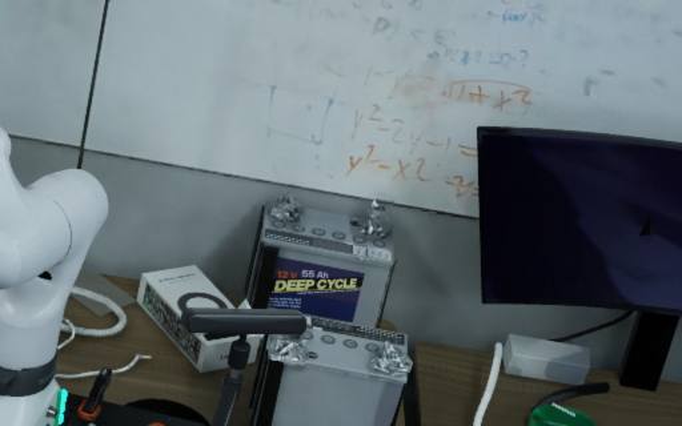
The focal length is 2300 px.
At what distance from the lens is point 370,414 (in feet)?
12.13

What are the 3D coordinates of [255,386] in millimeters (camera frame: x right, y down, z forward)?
(-142, 288, 3805)

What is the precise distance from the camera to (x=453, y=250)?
4159 millimetres

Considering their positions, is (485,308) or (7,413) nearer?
(7,413)

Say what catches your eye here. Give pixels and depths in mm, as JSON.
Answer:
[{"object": "thick white rope", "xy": [75, 290], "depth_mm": 4051}, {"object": "light grey rectangular block", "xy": [530, 349], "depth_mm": 4123}]

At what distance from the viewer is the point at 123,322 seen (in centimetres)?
398.1

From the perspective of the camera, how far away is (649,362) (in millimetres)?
4138

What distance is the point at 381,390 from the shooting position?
12.059 feet

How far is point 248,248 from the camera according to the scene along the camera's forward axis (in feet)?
13.62

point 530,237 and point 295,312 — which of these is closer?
point 295,312

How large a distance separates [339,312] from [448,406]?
9.94 inches

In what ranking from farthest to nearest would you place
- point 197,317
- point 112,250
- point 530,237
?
point 112,250 → point 530,237 → point 197,317

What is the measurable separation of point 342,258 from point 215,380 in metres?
0.30

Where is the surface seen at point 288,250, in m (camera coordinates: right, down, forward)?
(-0.091, 0.066, 3.964)

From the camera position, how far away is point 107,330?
3.96 m

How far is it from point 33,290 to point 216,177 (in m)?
0.98

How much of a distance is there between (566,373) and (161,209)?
78.3cm

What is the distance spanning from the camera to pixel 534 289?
13.013ft
